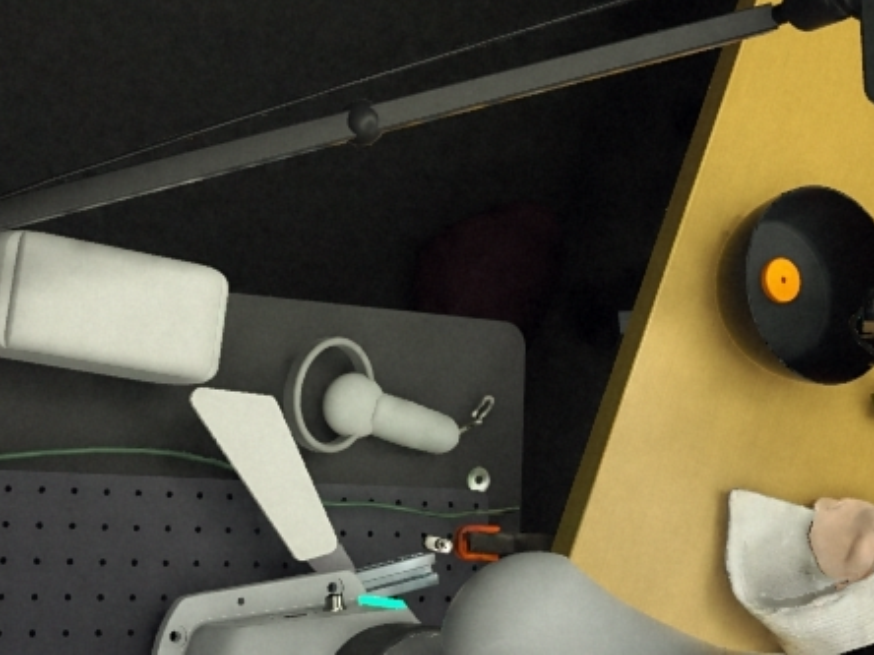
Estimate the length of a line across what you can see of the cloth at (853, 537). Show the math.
Physical size ≈ 7.1 cm
Opposite edges: (840, 499), (867, 576)
Size in pixels = √((867 - 840)² + (576 - 499)²) = 82 px
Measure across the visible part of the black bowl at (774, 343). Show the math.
Physical size ≈ 17.3 cm
Opposite edges: (786, 379), (817, 185)
Size in pixels = √((817 - 786)² + (379 - 185)²) = 196 px
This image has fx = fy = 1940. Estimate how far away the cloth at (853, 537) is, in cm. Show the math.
Distance from the camera = focal length × physical size / size in pixels = 1940 × 7.1 / 82 = 168.0 cm
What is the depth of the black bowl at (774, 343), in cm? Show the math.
Distance from the camera = focal length × physical size / size in pixels = 1940 × 17.3 / 196 = 171.2 cm
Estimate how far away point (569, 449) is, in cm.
277.2
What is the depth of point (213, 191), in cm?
255.2
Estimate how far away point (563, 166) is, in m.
2.85
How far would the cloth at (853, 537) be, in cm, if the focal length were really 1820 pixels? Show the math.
Distance from the camera = focal length × physical size / size in pixels = 1820 × 7.1 / 82 = 157.6 cm
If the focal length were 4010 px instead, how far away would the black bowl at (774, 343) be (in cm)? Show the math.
Distance from the camera = focal length × physical size / size in pixels = 4010 × 17.3 / 196 = 353.9 cm
